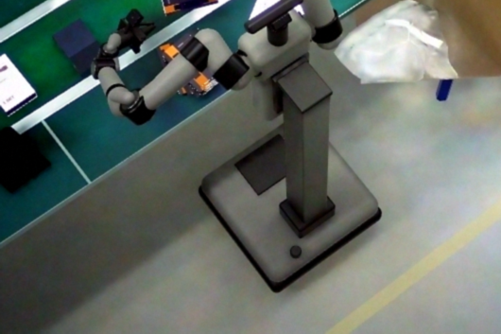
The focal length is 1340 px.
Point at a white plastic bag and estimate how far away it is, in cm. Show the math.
Location: (408, 56)
Endpoints: (345, 65), (442, 35)
Size in pixels = sqrt((442 - 345)**2 + (65 - 35)**2) = 102 px
True size ~ 36.4 cm
Distance = focal length * true size / size in pixels = 1340 * 36.4 / 102 = 478.2 cm
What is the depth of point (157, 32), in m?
4.370
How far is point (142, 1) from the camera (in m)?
4.419
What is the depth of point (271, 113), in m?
4.016
